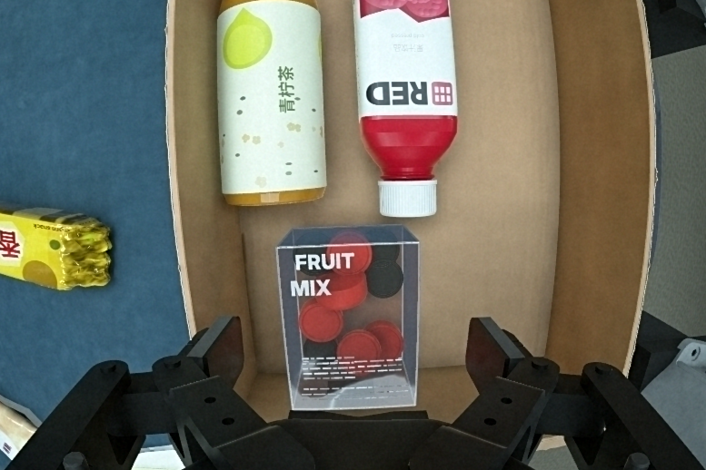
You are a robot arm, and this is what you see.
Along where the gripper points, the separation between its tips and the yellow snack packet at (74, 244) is 12 cm.
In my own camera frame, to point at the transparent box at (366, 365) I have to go down.
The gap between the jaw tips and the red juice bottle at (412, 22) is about 18 cm.
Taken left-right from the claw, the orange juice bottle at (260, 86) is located 5 cm left.
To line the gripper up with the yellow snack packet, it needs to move 22 cm left.
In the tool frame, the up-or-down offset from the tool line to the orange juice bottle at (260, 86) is 11 cm up.
